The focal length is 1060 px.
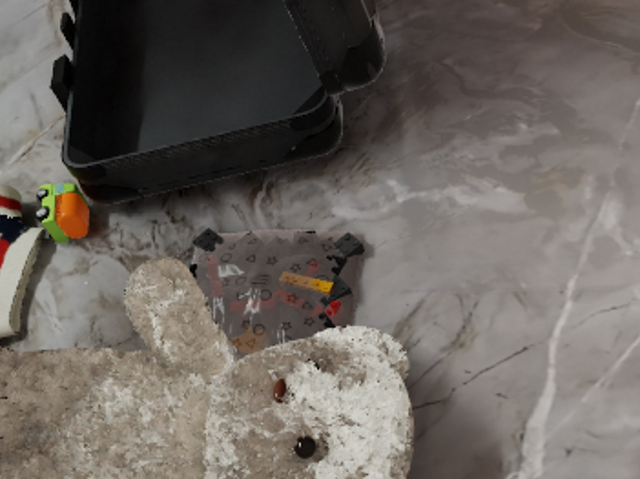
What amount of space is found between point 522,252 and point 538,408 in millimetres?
123

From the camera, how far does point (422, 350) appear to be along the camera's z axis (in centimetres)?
69.4

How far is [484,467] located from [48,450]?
26.6cm

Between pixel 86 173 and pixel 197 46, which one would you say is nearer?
pixel 86 173

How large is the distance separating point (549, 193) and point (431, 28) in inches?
8.41

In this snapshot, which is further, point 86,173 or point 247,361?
point 86,173

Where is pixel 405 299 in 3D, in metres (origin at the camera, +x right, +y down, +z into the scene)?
(0.059, 0.041, 0.723)

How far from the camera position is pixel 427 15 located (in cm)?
90.0

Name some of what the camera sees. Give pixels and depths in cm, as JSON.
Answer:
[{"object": "light grey teddy bear", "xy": [330, 425], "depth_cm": 58.6}, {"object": "dark grey hard case", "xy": [296, 6], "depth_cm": 70.7}]

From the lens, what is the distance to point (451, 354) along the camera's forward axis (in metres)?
0.69

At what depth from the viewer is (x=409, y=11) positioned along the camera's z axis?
909mm

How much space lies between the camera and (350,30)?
0.72 m

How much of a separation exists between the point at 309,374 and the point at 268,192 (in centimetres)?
26.1

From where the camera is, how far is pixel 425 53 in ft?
2.86

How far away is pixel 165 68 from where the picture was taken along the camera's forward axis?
0.94m

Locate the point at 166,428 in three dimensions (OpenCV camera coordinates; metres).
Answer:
(-0.088, 0.109, 0.614)

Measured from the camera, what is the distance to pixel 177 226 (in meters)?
0.82

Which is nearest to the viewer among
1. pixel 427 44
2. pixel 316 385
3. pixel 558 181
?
pixel 316 385
